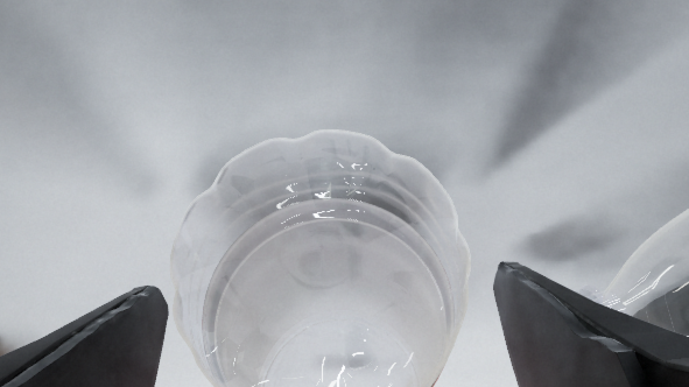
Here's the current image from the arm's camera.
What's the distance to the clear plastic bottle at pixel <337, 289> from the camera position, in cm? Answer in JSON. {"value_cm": 11.3}
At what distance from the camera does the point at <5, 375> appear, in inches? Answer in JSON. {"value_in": 3.6}
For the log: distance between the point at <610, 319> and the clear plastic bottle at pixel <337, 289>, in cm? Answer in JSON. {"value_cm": 5.0}
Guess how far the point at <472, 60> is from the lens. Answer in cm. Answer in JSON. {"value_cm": 11.7}
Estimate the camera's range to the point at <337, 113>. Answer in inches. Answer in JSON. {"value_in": 5.2}
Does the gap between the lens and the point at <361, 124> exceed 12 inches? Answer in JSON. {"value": false}
